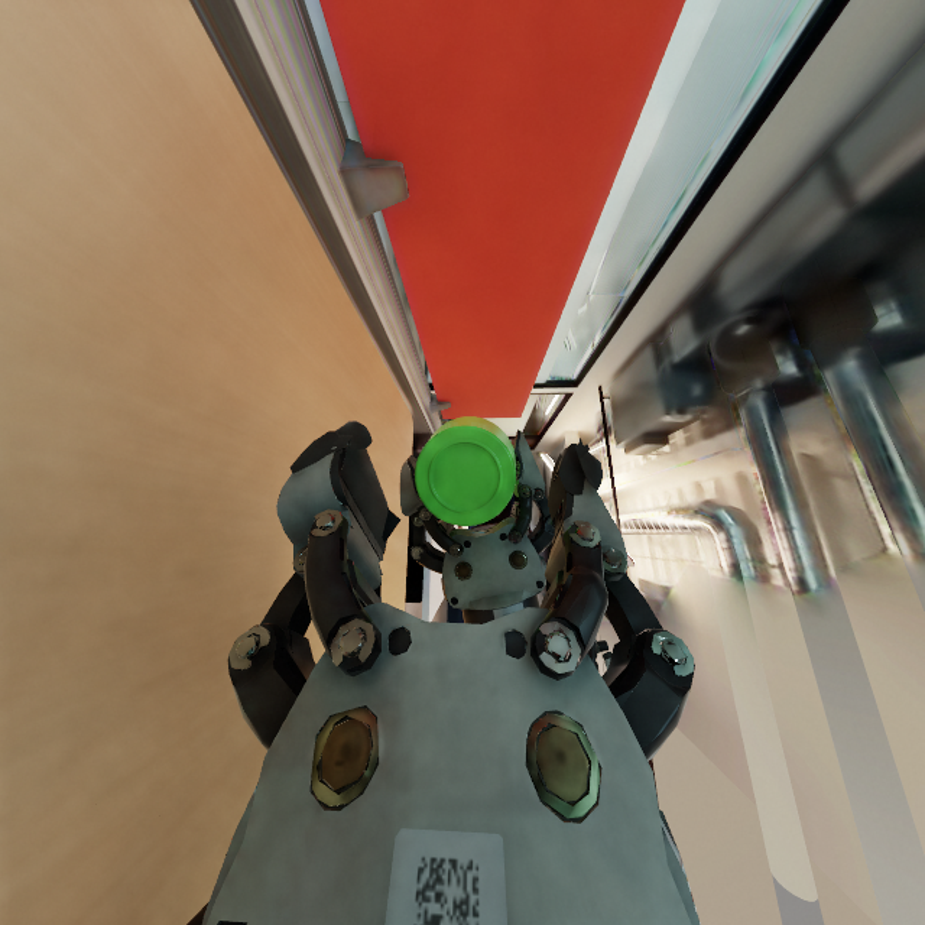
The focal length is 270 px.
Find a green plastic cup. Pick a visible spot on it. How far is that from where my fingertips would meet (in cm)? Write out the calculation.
Where the fingertips would meet: at (466, 449), depth: about 13.0 cm
Green plastic cup: at (450, 471), depth: about 13.9 cm
Ahead = object depth - fingertip depth = 13.9 - 13.0 = 0.9 cm
Right of the fingertips: about -0.8 cm
Down from the fingertips: about 1.1 cm
Total distance = sqrt(ahead^2 + right^2 + down^2) = sqrt(0.9^2 + (-0.8)^2 + 1.1^2) = 1.6 cm
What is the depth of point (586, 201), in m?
0.353
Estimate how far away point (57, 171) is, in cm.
12.9
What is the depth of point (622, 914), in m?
0.037
